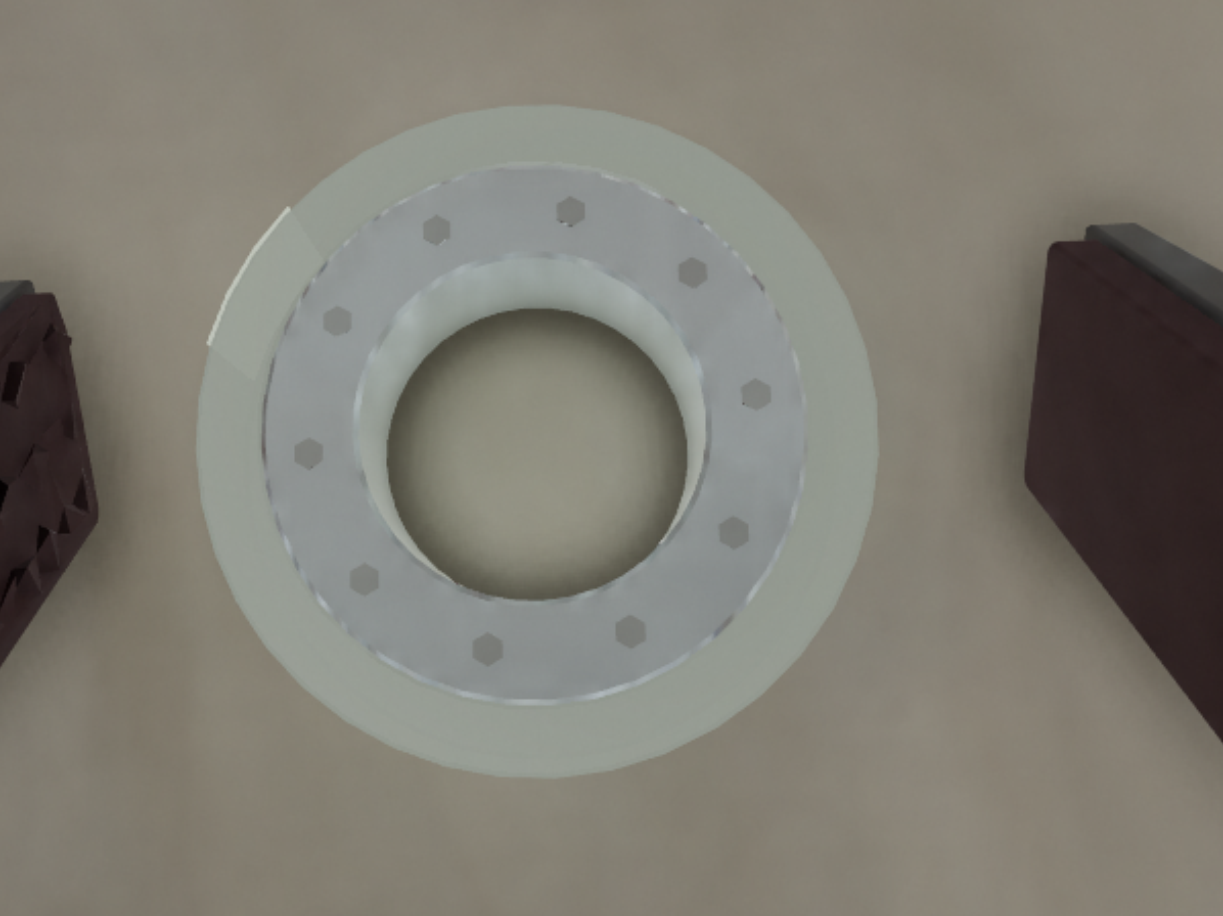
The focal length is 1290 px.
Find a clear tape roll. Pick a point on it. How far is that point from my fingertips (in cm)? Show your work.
Where the fingertips would meet: pixel (550, 386), depth ~ 9.8 cm
Clear tape roll: pixel (446, 215), depth ~ 9.7 cm
Forward = object depth - fingertip depth = 9.7 - 9.8 = -0.1 cm
Right of the fingertips ~ -0.8 cm
Down from the fingertips ~ -1.3 cm
Total distance = sqrt(forward**2 + right**2 + down**2) = sqrt((-0.1)**2 + (-0.8)**2 + (-1.3)**2) = 1.5 cm
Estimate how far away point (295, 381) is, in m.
0.096
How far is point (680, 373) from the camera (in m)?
0.102
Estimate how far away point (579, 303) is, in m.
0.108
